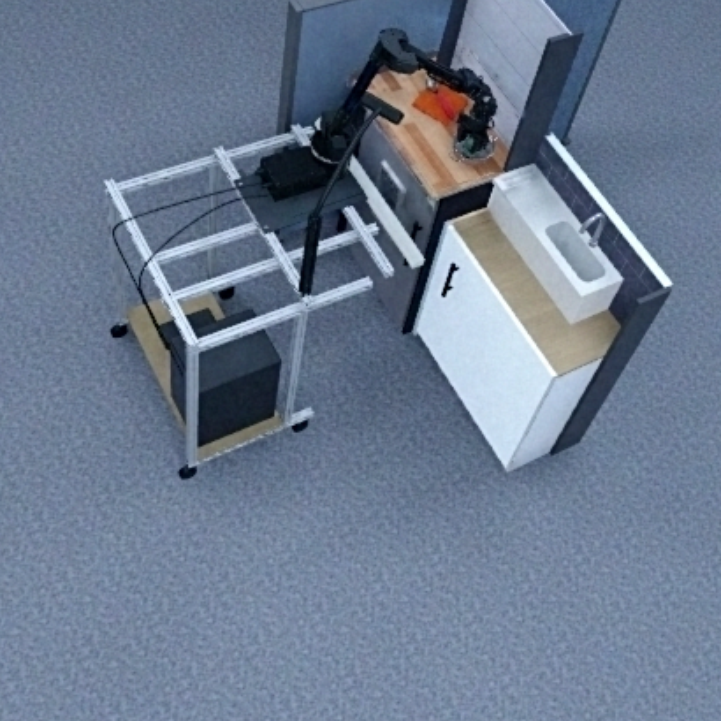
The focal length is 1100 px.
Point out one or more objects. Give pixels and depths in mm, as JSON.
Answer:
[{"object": "white cabinet", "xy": [486, 366], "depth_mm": 2687}]

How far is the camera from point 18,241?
3010 millimetres

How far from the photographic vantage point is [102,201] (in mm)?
3117

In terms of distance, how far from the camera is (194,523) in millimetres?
2655

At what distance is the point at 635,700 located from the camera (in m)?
2.560

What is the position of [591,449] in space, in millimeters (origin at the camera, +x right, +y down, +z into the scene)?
(607, 231, 2891)

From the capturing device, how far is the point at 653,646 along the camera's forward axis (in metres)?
2.632

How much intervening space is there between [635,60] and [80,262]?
2.013 m

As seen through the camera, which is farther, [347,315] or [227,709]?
[347,315]

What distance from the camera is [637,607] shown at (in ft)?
8.785

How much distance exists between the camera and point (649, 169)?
136.06 inches

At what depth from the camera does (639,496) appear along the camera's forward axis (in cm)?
283.5

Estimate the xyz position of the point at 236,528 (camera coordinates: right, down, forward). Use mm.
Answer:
(-291, 393, 2660)

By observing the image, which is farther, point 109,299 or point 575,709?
point 109,299

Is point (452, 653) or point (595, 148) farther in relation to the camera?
point (595, 148)

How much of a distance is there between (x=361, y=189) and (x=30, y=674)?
125.9 cm

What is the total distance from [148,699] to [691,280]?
6.236 feet

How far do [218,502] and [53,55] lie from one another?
1.577m
